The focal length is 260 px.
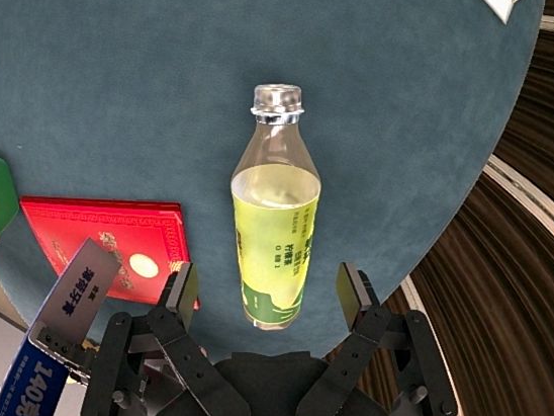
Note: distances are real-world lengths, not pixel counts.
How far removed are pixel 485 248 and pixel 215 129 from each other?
2.448 feet

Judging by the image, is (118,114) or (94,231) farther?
(94,231)

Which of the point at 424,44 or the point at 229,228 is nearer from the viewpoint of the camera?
the point at 424,44

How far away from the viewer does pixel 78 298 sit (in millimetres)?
184

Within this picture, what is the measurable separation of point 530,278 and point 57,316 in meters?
0.82

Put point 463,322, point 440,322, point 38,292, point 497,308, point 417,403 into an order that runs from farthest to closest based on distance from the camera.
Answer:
point 440,322 → point 463,322 → point 497,308 → point 38,292 → point 417,403

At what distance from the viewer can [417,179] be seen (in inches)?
8.50

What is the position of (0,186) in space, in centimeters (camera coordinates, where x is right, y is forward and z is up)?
(-30.7, 16.7, 2.0)

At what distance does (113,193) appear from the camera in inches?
8.25

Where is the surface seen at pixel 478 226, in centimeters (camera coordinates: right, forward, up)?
(57.9, 58.4, -5.7)

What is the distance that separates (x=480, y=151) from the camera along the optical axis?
0.657 ft

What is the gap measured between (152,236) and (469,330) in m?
0.84

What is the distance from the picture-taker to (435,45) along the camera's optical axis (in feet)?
0.48

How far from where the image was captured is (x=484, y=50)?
0.474ft

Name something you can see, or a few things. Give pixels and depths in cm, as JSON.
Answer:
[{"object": "clear plastic bottle", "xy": [276, 271], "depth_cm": 18.4}, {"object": "long carton box", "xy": [40, 380], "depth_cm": 11.2}]

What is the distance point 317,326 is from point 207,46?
1.187 ft

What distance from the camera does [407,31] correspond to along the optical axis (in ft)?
0.47

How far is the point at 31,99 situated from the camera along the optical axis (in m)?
0.15
